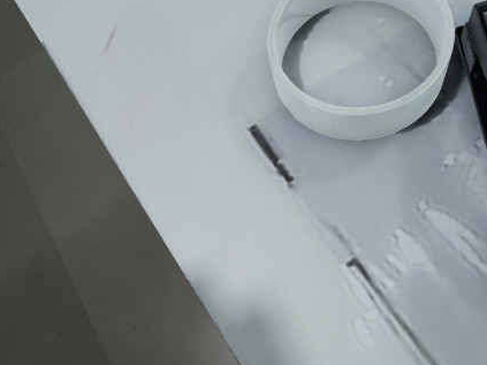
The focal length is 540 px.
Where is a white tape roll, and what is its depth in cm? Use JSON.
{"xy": [438, 24], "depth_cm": 29.0}
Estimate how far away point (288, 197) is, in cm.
29.8
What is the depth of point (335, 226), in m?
0.288
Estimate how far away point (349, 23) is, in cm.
32.3
